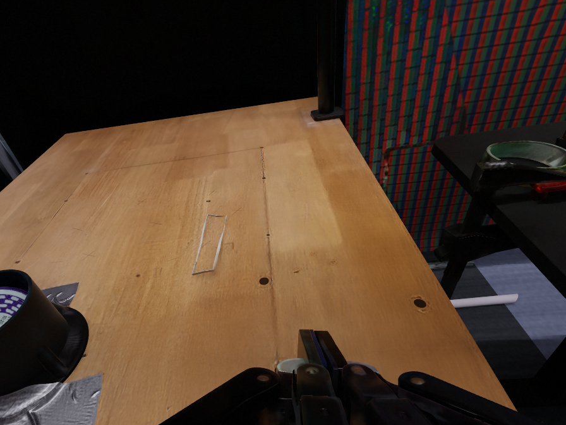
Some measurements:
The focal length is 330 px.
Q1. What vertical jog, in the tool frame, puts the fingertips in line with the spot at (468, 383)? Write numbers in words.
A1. down by forty-five millimetres

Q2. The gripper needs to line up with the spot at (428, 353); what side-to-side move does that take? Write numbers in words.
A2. right by ninety-six millimetres

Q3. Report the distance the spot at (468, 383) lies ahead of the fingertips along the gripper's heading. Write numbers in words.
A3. forty-nine millimetres

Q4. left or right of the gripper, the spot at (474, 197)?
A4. right

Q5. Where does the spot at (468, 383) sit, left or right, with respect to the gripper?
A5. right

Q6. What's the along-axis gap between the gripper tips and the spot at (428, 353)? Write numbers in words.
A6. sixty-nine millimetres

